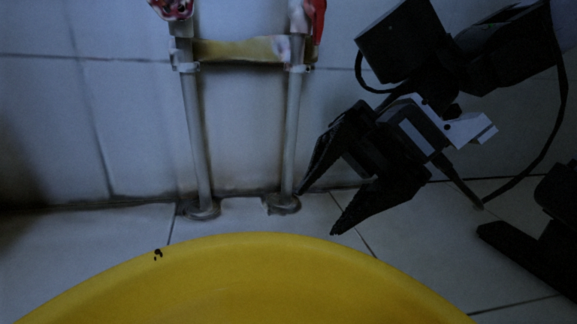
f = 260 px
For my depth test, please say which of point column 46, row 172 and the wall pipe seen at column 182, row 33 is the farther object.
It's point column 46, row 172.
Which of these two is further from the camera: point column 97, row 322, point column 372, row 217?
Point column 372, row 217 is the farther one.
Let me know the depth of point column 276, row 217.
The camera is 45.9 cm from point column 276, row 217.
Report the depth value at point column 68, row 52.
Its depth is about 36.0 cm.
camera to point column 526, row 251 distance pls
Estimated at 39.6 cm.
